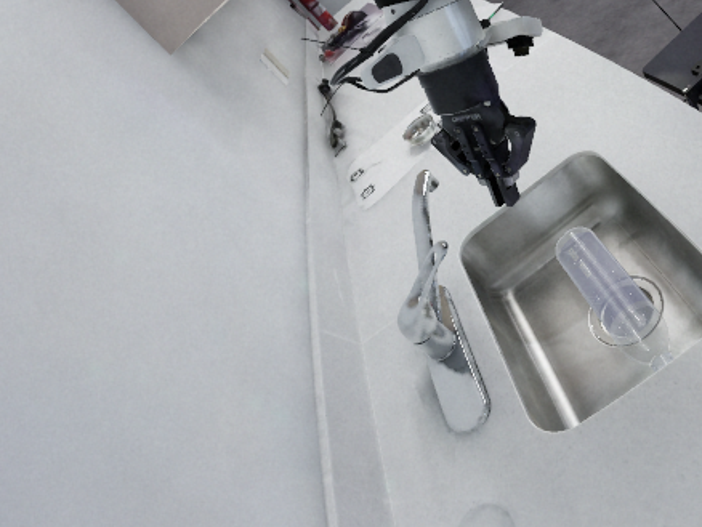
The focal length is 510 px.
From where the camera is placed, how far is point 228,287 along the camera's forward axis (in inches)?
24.86

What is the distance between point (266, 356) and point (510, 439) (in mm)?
300

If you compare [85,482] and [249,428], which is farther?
[249,428]

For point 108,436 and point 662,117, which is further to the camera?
point 662,117

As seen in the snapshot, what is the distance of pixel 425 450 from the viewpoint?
1.943 feet

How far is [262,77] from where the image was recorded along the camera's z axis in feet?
4.29

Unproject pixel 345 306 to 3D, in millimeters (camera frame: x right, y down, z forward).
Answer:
(-10, 72, 843)

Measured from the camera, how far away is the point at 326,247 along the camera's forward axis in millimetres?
932

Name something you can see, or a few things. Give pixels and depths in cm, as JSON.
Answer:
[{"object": "chrome faucet fixture", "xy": [460, 409], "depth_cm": 57.9}, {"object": "chrome tap lever handle", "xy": [423, 316], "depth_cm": 59.2}, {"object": "chrome faucet spout", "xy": [419, 207], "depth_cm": 66.0}, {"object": "clear bottle", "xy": [590, 260], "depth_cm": 66.9}]

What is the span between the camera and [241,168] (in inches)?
34.20

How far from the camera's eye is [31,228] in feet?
1.34

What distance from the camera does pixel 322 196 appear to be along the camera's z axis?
1091 mm

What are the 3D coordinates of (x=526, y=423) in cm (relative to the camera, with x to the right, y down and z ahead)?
(18.8, 18.1, 51.7)

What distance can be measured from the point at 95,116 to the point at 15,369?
0.38m

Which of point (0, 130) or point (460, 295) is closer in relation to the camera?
point (0, 130)

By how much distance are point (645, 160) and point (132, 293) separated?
0.65m

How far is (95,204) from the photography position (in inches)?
19.92

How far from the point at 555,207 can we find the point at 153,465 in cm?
68.5
